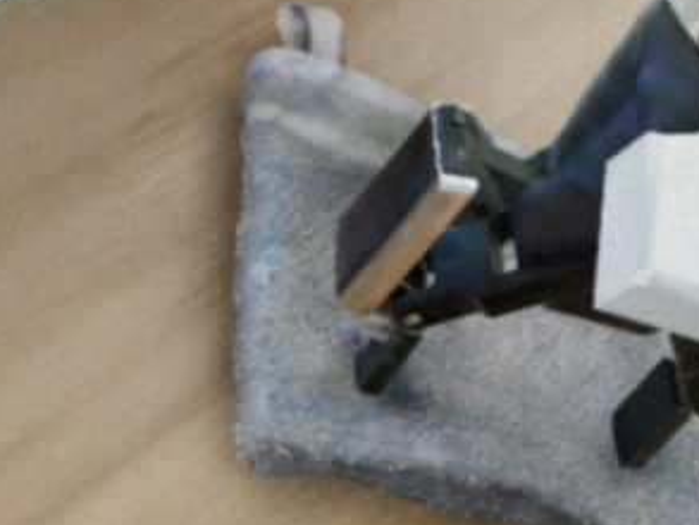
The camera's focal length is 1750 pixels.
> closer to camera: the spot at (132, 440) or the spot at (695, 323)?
The spot at (695, 323) is the nearer one.
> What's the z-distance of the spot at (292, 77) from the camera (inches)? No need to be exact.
24 inches, roughly.
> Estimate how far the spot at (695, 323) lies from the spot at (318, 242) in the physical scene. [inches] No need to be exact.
Close to 8 inches.
